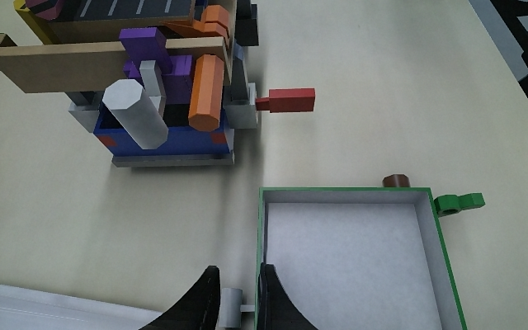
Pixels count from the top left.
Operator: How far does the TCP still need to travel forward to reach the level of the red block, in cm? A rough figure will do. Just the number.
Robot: 10
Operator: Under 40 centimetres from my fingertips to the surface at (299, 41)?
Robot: yes
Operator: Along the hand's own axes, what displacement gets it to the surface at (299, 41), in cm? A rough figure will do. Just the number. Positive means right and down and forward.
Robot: [6, -15, 24]
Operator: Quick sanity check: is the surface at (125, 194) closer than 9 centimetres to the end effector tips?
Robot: no
